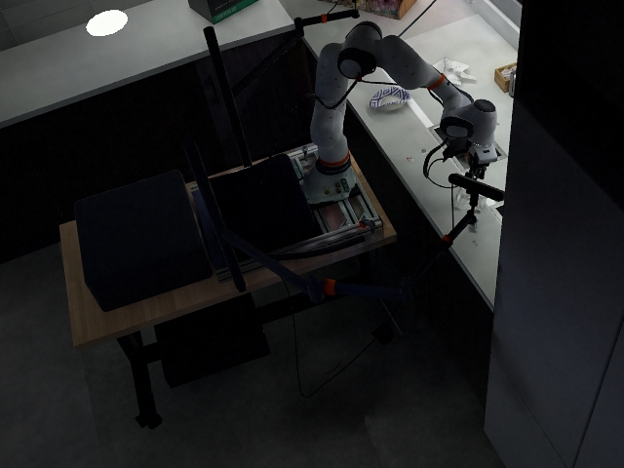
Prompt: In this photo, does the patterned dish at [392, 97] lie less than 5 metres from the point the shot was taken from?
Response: Yes.

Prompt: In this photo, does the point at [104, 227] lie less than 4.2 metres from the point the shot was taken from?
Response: Yes.

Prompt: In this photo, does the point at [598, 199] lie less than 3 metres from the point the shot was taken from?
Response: Yes.

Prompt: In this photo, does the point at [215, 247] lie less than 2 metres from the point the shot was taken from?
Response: No.

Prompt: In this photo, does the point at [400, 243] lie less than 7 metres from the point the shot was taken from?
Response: Yes.

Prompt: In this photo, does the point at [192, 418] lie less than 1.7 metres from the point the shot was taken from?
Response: No.

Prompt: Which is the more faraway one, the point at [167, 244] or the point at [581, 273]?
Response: point at [167, 244]

